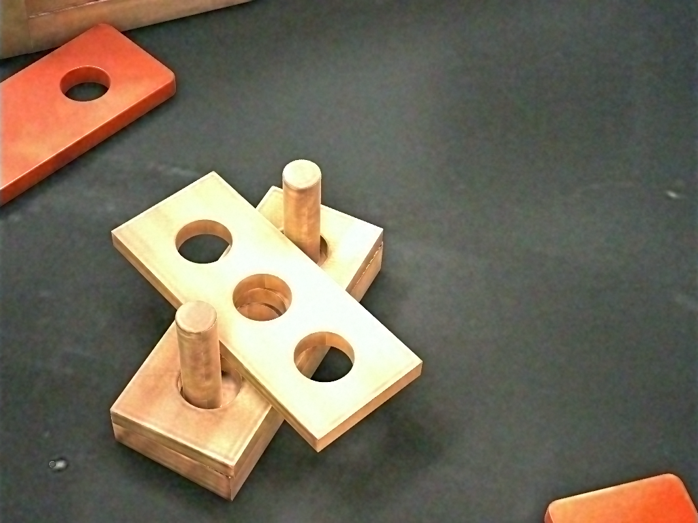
Seen from the camera, the thin wooden strip near (377, 381) lies at a depth of 25.6 cm.
The depth gap between the surface at (240, 464) and the farther surface at (14, 107) is 6.7 cm.
The range from the camera to the surface at (150, 152) is 32.0 cm.
Seen from the camera, the red-orange strip near (137, 81) lies at a depth of 32.7 cm.
Comparing the surface at (110, 179) and the surface at (330, 521), the more distant object is the surface at (110, 179).
In camera coordinates, the surface at (54, 96) has a depth of 32.2 cm.
